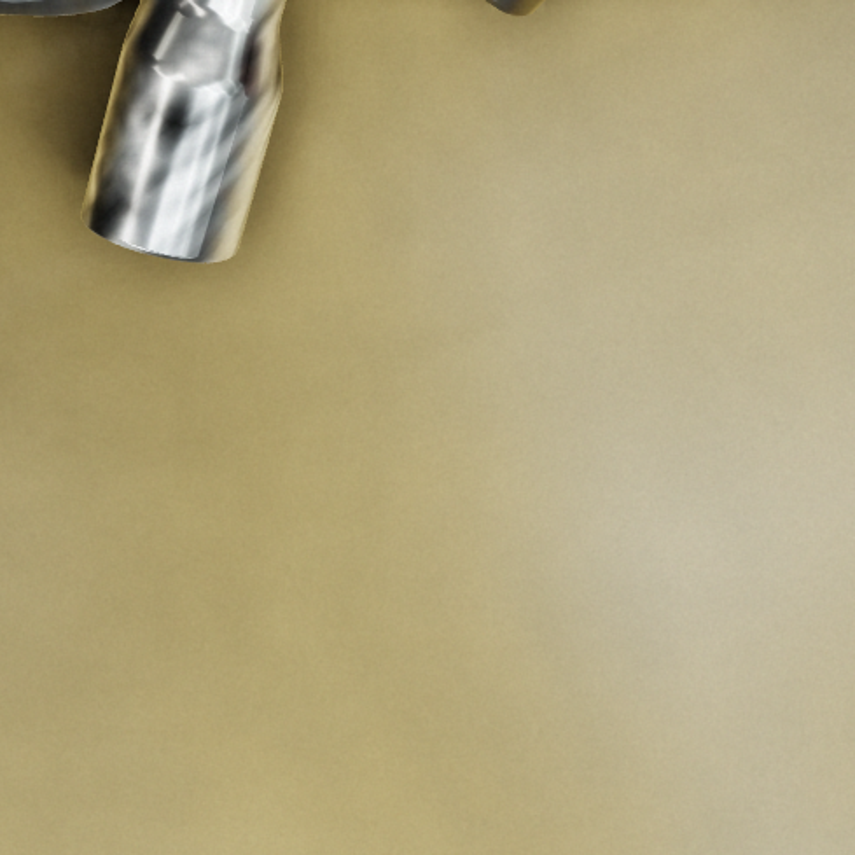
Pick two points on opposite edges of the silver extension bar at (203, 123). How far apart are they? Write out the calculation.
True span ≈ 1.2 cm
Opposite edges: (108, 99), (269, 141)
Span in the image = √((269 - 108)² + (141 - 99)²) = 166 px
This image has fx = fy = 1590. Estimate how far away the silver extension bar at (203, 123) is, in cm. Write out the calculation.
Depth = focal length · true span / span in the image = 1590 · 1.2 / 166 = 11.5 cm
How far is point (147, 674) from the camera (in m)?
0.141
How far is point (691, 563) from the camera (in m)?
0.136
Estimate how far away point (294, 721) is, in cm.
14.3
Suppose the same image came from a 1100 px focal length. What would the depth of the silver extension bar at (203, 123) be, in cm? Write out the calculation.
Depth = focal length · true span / span in the image = 1100 · 1.2 / 166 = 8.0 cm
